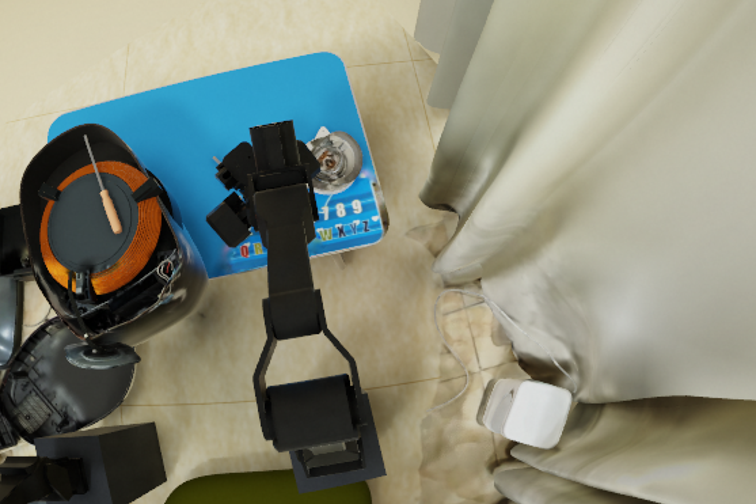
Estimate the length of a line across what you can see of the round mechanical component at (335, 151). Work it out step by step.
Physical size ≈ 10.1 cm
Edges: (334, 131), (338, 187)
Apparent size = √((338 − 334)² + (187 − 131)²) = 56 px
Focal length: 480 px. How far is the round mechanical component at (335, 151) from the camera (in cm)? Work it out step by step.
Depth = focal length × physical size ÷ apparent size = 480 × 10.1 ÷ 56 = 86.6 cm
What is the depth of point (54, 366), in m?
1.00
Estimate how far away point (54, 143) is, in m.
0.71
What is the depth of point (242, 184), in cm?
66.7
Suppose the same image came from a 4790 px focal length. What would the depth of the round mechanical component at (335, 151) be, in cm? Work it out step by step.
Depth = focal length × physical size ÷ apparent size = 4790 × 10.1 ÷ 56 = 863.9 cm
